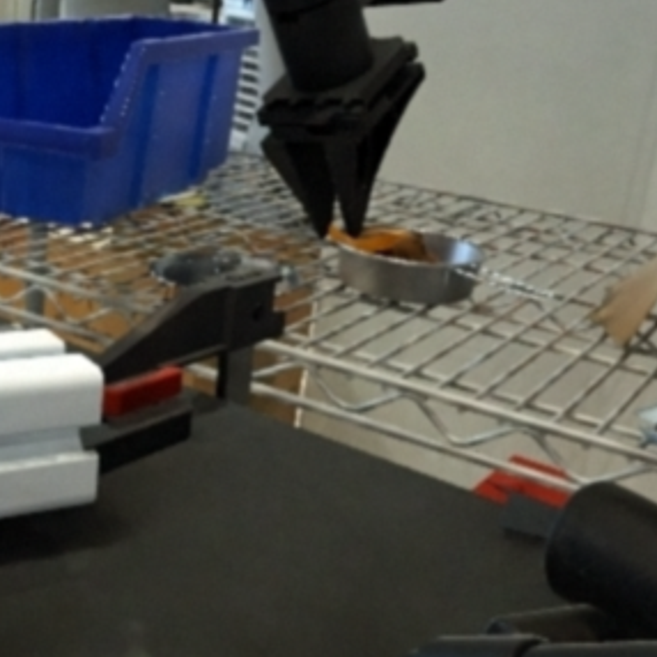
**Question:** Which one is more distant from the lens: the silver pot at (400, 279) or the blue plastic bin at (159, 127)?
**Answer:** The blue plastic bin is farther.

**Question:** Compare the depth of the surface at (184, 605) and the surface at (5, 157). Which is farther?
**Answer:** The surface at (5, 157) is deeper.

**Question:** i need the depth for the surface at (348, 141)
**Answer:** It's 71.3 cm away.

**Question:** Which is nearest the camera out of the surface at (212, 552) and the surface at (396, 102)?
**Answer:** The surface at (212, 552) sits closer.

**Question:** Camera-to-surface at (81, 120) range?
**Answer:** Close to 98.2 cm.

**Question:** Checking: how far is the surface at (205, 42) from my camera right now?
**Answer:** About 91.3 cm.

